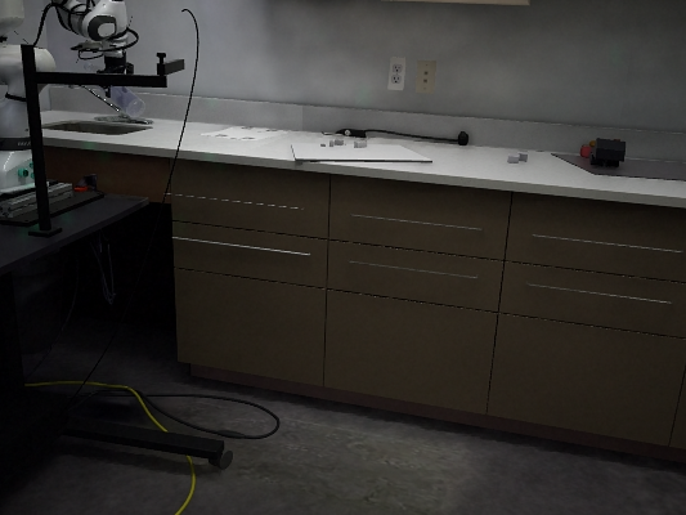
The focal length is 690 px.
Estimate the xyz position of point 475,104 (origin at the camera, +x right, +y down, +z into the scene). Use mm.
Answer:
(487, -560, 2507)

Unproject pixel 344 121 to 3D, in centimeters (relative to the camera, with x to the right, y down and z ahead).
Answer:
(0.5, -52.5, 265.1)

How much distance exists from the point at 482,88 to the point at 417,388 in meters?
1.10

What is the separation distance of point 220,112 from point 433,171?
1.13 m

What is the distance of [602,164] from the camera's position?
2.21m

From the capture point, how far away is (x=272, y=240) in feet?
7.28

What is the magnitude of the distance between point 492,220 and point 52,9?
207.7 centimetres

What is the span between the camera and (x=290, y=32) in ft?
8.61

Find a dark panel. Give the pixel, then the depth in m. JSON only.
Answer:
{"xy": [667, 173], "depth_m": 2.139}

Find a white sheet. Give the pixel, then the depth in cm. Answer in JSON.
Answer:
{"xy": [260, 133], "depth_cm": 260.1}

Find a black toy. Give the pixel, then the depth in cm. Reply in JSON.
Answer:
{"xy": [615, 149], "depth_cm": 213.9}

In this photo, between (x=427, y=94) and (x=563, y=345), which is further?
(x=427, y=94)

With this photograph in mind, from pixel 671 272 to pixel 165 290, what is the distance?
1.94 metres

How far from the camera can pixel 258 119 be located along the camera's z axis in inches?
108.14

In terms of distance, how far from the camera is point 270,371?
2364mm

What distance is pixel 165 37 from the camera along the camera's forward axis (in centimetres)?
277.1

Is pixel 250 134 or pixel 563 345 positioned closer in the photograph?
pixel 563 345

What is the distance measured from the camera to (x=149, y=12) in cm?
275.8

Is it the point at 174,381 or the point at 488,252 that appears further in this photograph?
the point at 174,381

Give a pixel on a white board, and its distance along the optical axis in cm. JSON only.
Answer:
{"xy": [328, 152], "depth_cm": 221.0}

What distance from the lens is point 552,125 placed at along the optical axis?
8.005 feet

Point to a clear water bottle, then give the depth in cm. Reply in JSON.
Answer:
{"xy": [130, 107], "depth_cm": 244.6}
